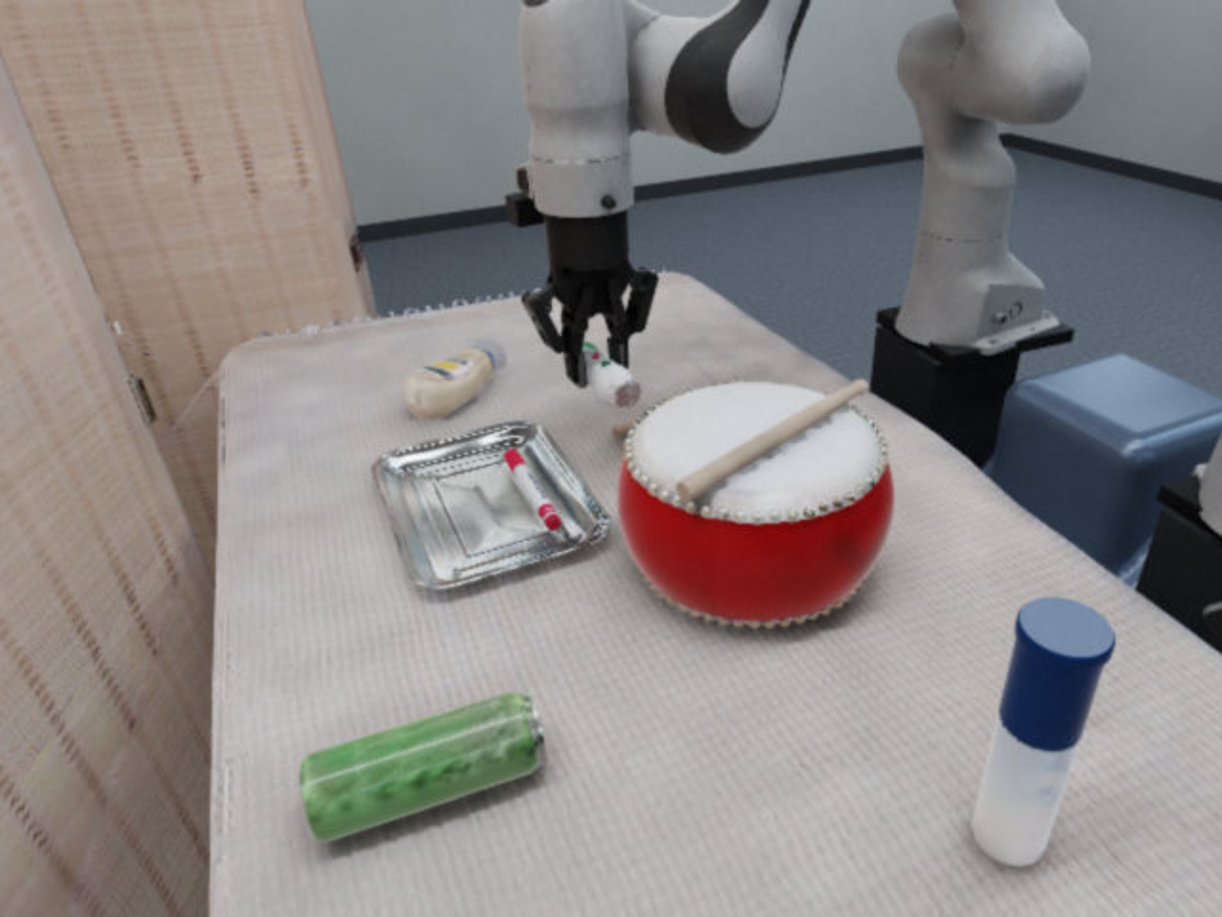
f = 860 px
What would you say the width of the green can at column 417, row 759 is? 56 millimetres.
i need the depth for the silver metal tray 906 millimetres.
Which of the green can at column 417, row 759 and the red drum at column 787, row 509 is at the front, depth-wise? The green can.
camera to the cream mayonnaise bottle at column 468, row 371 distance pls 1043 millimetres.
